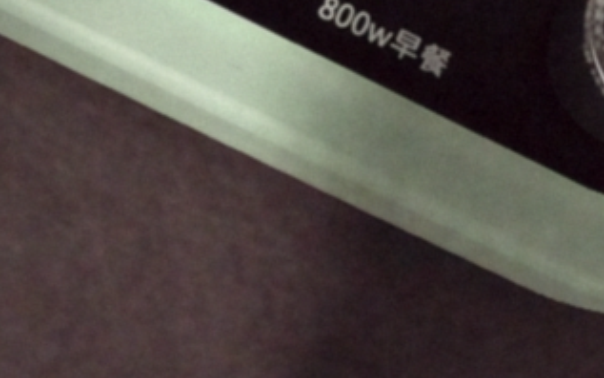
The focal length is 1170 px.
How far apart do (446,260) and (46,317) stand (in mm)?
88

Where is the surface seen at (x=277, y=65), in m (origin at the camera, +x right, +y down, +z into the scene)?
(-0.004, -0.021, 0.202)

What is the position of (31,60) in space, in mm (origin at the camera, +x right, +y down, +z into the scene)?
(-59, -28, 254)

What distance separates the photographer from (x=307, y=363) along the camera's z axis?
0.830 ft

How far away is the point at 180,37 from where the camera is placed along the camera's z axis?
201 mm

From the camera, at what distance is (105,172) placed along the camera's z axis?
25.3 centimetres

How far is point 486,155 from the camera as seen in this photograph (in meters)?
0.205

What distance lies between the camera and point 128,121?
0.835 ft

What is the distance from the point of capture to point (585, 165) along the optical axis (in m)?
0.207

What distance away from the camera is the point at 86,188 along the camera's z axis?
252 millimetres

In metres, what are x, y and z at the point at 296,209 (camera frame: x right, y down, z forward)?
(-0.001, 0.004, 0.257)

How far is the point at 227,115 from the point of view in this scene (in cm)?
20.2

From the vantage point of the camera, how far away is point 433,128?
8.05 inches

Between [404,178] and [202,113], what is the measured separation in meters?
0.037
